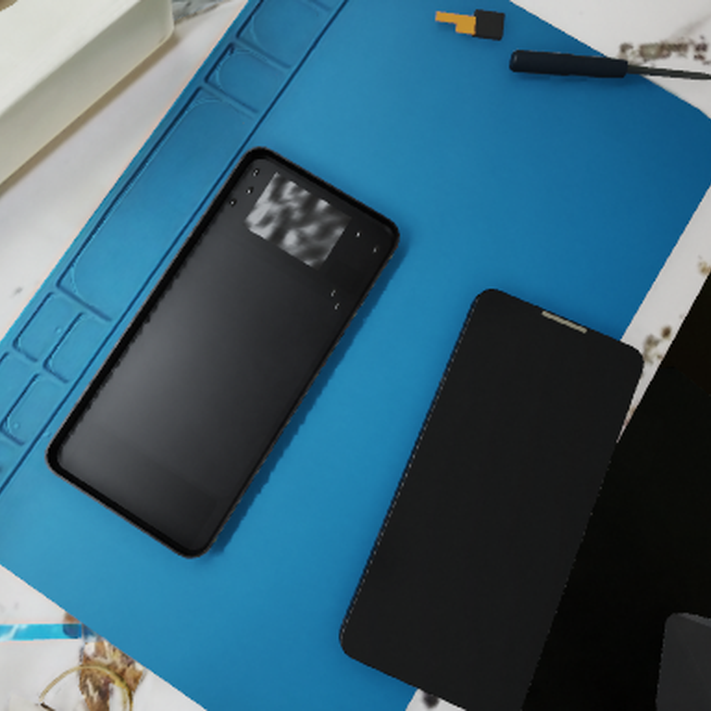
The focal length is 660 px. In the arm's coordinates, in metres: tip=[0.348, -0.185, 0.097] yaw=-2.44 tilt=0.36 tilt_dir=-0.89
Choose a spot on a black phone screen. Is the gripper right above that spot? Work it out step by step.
Black phone screen: pixel (480, 630)
Going straight down, the gripper lands at: (302, 525)
Gap right in the image: about 0.064 m
Gap up in the image: about -0.036 m
Image right, in the arm's axes = (cos(yaw), sin(yaw)) = (cos(-2.44), sin(-2.44)) = (-0.764, -0.645)
Image up, in the arm's axes = (-sin(yaw), cos(yaw)) = (0.645, -0.764)
Move = gap right * image right + gap up * image up = 0.064 * (-0.764, -0.645) + (-0.036) * (0.645, -0.764) = (-0.072, -0.014) m
New position = tip + move = (0.348, -0.185) + (-0.072, -0.014) = (0.276, -0.199) m
Length of the move = sqrt((-0.072)^2 + (-0.014)^2) = 0.073 m
Lined up (within 0.02 m)? 0.073 >= 0.02, so no
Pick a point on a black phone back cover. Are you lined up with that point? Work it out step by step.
Black phone back cover: pixel (241, 350)
Going straight down, the gripper lands at: (302, 525)
Gap right in the image: about -0.024 m
Gap up in the image: about 0.066 m
Image right, in the arm's axes = (cos(yaw), sin(yaw)) = (cos(-2.44), sin(-2.44)) = (-0.764, -0.645)
Image up, in the arm's axes = (-sin(yaw), cos(yaw)) = (0.645, -0.764)
Move = gap right * image right + gap up * image up = -0.024 * (-0.764, -0.645) + 0.066 * (0.645, -0.764) = (0.061, -0.035) m
New position = tip + move = (0.348, -0.185) + (0.061, -0.035) = (0.409, -0.220) m
Length of the move = sqrt(0.061^2 + (-0.035)^2) = 0.070 m
Lined up (within 0.02 m)? 0.070 >= 0.02, so no
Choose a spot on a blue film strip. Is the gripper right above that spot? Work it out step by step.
Blue film strip: pixel (4, 634)
Going straight down, the gripper lands at: (302, 525)
Gap right in the image: about -0.109 m
Gap up in the image: about -0.040 m
Image right, in the arm's axes = (cos(yaw), sin(yaw)) = (cos(-2.44), sin(-2.44)) = (-0.764, -0.645)
Image up, in the arm's axes = (-sin(yaw), cos(yaw)) = (0.645, -0.764)
Move = gap right * image right + gap up * image up = -0.109 * (-0.764, -0.645) + (-0.040) * (0.645, -0.764) = (0.057, 0.101) m
New position = tip + move = (0.348, -0.185) + (0.057, 0.101) = (0.405, -0.084) m
Length of the move = sqrt(0.057^2 + 0.101^2) = 0.116 m
Lined up (within 0.02 m)? 0.116 >= 0.02, so no
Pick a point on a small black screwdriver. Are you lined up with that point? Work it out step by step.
Small black screwdriver: pixel (613, 65)
Going straight down, the gripper lands at: (302, 525)
Gap right in the image: about 0.127 m
Gap up in the image: about 0.185 m
Image right, in the arm's axes = (cos(yaw), sin(yaw)) = (cos(-2.44), sin(-2.44)) = (-0.764, -0.645)
Image up, in the arm's axes = (-sin(yaw), cos(yaw)) = (0.645, -0.764)
Move = gap right * image right + gap up * image up = 0.127 * (-0.764, -0.645) + 0.185 * (0.645, -0.764) = (0.022, -0.223) m
New position = tip + move = (0.348, -0.185) + (0.022, -0.223) = (0.370, -0.408) m
Length of the move = sqrt(0.022^2 + (-0.223)^2) = 0.224 m
Lined up (within 0.02 m)? 0.224 >= 0.02, so no
